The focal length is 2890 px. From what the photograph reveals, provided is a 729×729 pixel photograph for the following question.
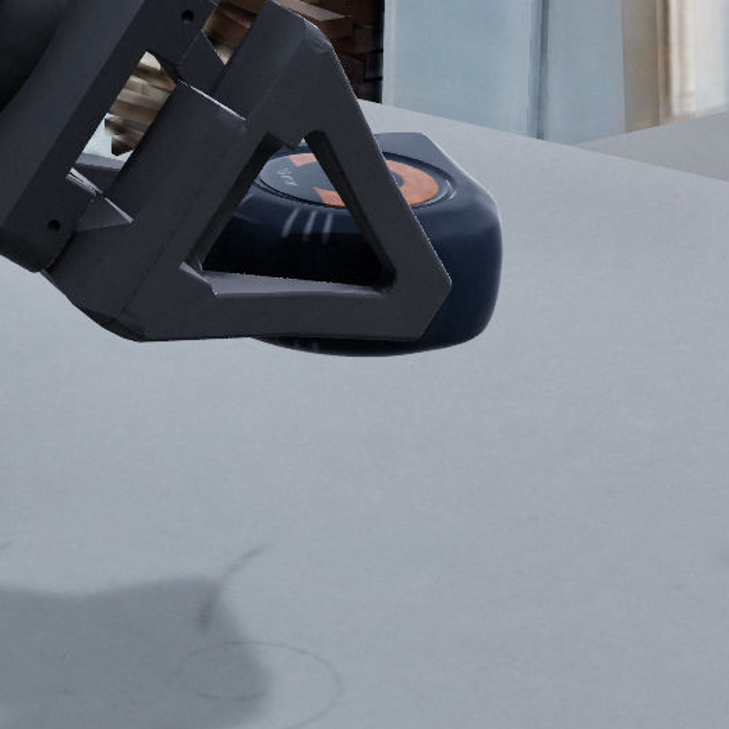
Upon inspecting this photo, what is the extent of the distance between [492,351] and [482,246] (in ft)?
1.040

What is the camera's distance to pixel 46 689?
2.267ft

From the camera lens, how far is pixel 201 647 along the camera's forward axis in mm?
715

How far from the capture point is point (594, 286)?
967 millimetres

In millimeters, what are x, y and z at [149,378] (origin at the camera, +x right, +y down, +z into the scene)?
(-65, 4, 876)

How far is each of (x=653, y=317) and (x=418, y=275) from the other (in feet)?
1.230

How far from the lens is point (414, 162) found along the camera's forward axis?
0.624 m

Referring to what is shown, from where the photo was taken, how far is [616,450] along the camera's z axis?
2.753 ft

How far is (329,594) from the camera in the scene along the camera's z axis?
0.745m

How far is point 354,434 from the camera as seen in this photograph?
33.17 inches

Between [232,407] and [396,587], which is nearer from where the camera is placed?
[396,587]

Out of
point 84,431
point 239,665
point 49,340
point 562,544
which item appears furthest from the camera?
point 49,340

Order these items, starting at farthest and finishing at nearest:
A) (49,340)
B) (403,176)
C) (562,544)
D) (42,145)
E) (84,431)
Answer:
(49,340) > (84,431) > (562,544) > (403,176) > (42,145)

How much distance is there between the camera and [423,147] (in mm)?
633

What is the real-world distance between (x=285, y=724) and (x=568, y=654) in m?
0.080

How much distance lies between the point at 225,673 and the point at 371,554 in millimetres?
79

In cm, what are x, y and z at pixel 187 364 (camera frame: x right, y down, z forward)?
(-5.4, 0.0, 88.8)

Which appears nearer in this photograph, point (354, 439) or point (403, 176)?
point (403, 176)

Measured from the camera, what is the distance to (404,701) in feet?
2.275

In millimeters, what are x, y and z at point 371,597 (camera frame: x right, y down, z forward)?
(2, 60, 744)

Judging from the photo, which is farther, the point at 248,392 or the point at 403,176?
the point at 248,392

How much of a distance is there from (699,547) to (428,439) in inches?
3.81
